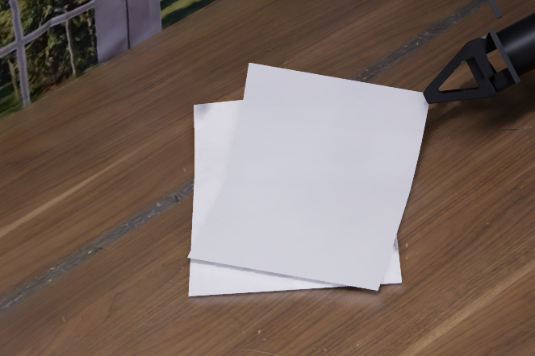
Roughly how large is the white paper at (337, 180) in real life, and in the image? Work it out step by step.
True span ~ 21.3 cm
Edges: (230, 161), (409, 193)
Span in pixels = sqrt((409 - 230)**2 + (193 - 161)**2) = 182 px
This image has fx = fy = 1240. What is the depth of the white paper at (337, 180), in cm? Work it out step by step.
Distance from the camera = focal length * true span / span in pixels = 1240 * 21.3 / 182 = 145.1 cm
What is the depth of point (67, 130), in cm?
156.4
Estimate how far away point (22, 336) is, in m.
1.339
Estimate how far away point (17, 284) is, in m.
1.392
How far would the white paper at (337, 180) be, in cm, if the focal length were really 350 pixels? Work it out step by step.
Distance from the camera = focal length * true span / span in pixels = 350 * 21.3 / 182 = 41.0 cm
